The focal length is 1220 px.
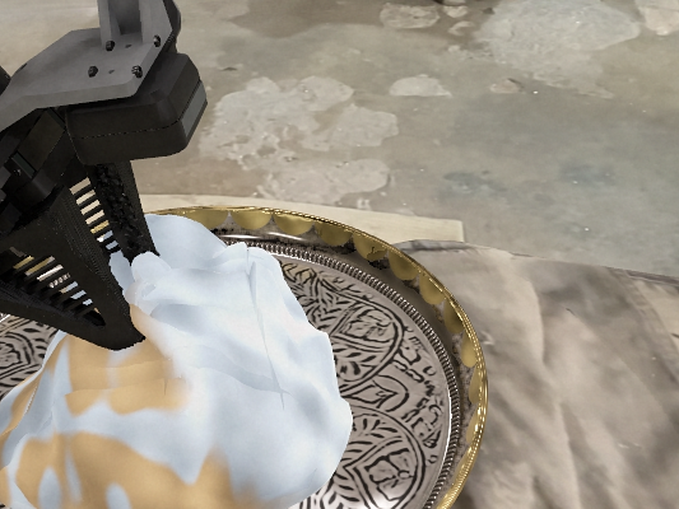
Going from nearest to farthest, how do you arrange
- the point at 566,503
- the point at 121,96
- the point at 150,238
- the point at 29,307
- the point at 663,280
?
the point at 121,96
the point at 29,307
the point at 150,238
the point at 566,503
the point at 663,280

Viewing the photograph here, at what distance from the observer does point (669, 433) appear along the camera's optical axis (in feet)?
2.07

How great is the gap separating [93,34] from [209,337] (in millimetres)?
129

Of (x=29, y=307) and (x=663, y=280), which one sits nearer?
(x=29, y=307)

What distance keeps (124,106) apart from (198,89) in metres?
0.03

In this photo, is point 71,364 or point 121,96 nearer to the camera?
point 121,96

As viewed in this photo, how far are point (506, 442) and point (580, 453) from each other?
0.127 ft

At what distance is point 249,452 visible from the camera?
1.580 ft

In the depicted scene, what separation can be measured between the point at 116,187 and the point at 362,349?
0.19m

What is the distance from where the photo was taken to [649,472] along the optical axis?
611 mm

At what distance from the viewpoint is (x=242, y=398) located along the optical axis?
480 mm

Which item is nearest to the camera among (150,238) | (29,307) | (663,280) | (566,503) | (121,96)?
(121,96)

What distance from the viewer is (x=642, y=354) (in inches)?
26.69

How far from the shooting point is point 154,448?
47.4 cm

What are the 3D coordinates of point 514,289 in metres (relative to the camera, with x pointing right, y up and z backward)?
(0.101, -0.020, -0.702)

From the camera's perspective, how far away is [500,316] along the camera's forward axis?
26.75 inches

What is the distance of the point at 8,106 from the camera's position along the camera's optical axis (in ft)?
1.39

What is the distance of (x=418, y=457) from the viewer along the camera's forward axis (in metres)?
0.58

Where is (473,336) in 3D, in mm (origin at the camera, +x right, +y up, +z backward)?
(67, -41, -614)

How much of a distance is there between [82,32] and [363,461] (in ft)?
0.80

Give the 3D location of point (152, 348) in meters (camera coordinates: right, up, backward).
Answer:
(-0.076, -0.038, -0.498)

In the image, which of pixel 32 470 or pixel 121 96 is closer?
pixel 121 96

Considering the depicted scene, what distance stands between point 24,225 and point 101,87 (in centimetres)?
6.5
